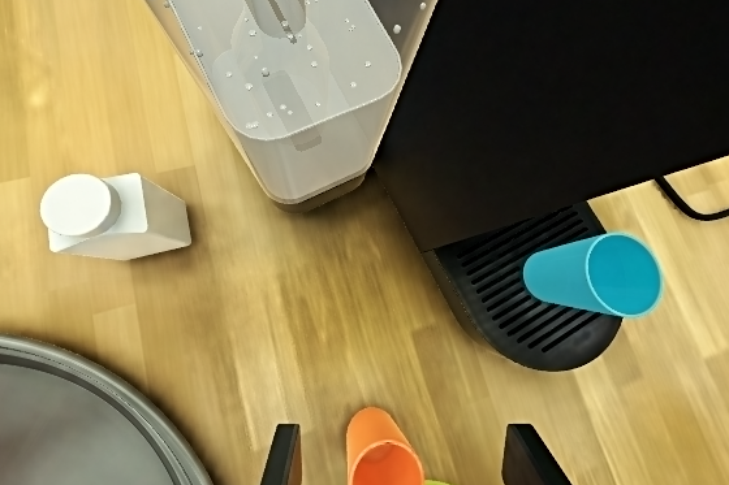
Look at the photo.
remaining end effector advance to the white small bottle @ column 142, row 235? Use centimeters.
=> 7.1 centimeters
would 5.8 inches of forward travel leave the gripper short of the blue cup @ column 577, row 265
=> no
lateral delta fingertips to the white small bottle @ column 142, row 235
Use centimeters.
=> 12.8 centimeters to the left
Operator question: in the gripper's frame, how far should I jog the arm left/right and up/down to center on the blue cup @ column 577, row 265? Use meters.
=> 0.098 meters to the right, 0.037 meters up
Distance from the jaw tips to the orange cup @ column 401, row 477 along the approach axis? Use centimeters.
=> 5.0 centimeters
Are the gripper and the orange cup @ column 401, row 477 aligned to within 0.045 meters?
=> no
